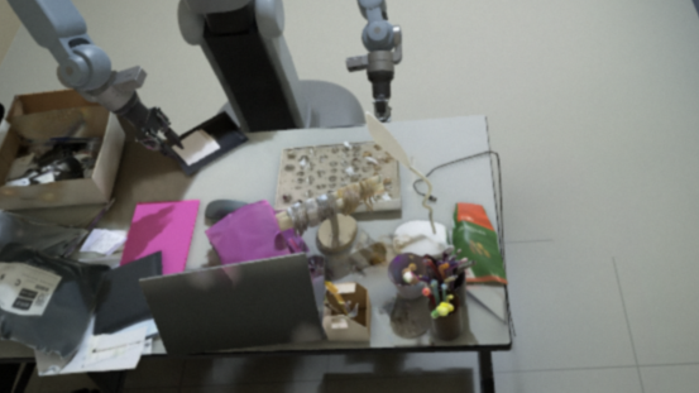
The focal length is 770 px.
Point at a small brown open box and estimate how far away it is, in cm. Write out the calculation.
Pixel: (340, 325)
Edge pixels: (346, 281), (346, 341)
Size in pixels = 341 - 281 = 60 px
True size ≈ 12.1 cm
Depth = focal length * true size / size in pixels = 770 * 12.1 / 60 = 155.3 cm
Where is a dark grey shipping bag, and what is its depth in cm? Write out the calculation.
Pixel: (44, 305)
Edge pixels: (21, 342), (51, 255)
Size in pixels = sqrt((51 - 21)^2 + (342 - 255)^2) = 92 px
True size ≈ 20.6 cm
Depth = focal length * true size / size in pixels = 770 * 20.6 / 92 = 172.4 cm
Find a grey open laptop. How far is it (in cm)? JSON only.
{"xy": [297, 292], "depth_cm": 147.6}
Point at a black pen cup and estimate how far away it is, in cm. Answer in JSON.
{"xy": [451, 282], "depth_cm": 154.3}
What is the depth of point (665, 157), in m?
2.69
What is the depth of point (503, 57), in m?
3.13
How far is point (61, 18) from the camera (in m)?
1.57
